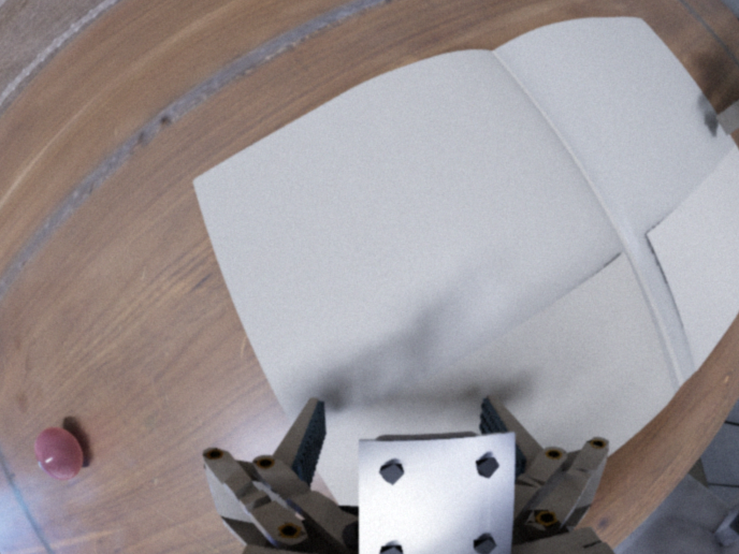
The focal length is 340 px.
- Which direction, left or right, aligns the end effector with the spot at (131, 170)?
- Left.
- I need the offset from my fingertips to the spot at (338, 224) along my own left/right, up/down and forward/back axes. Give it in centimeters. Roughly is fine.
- Left: 3 centimeters / up: 9 centimeters / forward: 3 centimeters.
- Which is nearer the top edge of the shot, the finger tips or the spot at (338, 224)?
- The spot at (338, 224).
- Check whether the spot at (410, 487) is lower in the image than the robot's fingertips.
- Yes.
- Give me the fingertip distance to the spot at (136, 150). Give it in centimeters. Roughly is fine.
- 26 centimeters.
